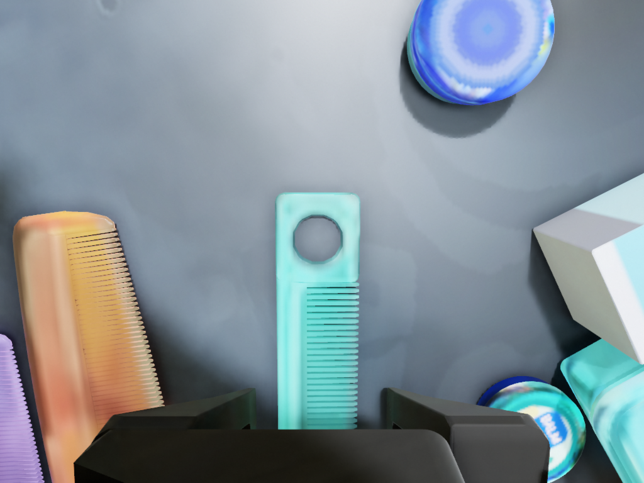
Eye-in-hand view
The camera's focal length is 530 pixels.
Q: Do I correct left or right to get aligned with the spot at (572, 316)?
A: right
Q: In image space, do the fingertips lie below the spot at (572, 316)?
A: yes
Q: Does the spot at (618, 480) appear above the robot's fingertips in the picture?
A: no
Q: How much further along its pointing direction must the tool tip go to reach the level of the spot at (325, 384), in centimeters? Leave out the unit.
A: 0.6
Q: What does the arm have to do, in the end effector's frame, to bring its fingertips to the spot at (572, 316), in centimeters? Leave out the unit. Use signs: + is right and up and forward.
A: (8.8, 3.0, 0.7)
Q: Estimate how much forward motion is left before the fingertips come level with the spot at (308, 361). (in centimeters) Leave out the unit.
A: 0.6
